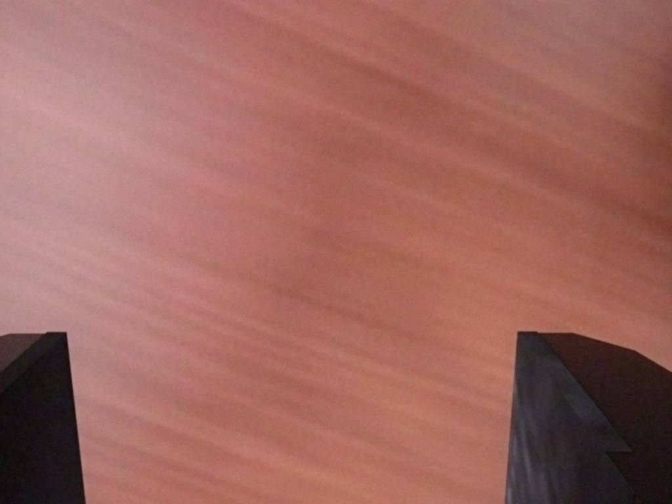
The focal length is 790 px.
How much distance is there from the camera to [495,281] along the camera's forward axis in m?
0.15

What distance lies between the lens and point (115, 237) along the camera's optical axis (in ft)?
0.47

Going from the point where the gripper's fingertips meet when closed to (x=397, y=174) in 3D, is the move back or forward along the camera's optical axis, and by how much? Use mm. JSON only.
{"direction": "forward", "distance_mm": 57}

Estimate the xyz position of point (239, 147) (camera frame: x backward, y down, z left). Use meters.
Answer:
(-0.139, -0.018, 0.017)

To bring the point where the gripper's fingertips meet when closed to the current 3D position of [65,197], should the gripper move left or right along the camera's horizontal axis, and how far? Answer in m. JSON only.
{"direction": "left", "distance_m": 0.044}

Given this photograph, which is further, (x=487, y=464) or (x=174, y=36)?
(x=487, y=464)

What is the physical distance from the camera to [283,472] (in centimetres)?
15.5

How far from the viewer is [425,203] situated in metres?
0.14

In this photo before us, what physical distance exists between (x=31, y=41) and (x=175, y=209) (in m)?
0.04

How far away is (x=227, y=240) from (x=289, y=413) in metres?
0.04

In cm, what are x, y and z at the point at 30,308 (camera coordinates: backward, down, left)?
(-14.5, 1.0, 5.7)

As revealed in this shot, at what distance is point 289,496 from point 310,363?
0.094ft

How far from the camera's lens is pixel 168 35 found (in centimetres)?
13.3

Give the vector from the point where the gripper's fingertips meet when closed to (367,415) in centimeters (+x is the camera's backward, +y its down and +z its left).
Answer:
(-6.9, 1.3, -1.1)

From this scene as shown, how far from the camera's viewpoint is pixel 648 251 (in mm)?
146

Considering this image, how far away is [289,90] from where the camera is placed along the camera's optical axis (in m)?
0.14

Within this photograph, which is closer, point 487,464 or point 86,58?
point 86,58

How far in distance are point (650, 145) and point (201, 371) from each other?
92mm

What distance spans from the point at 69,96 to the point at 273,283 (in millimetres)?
48

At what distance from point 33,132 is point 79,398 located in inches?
2.00

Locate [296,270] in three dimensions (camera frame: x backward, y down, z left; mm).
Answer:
(-145, 3, 7)

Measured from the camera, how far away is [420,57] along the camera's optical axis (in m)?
0.14

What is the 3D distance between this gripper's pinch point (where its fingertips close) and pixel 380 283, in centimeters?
6.5

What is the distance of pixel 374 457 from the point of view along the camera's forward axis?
0.509 feet
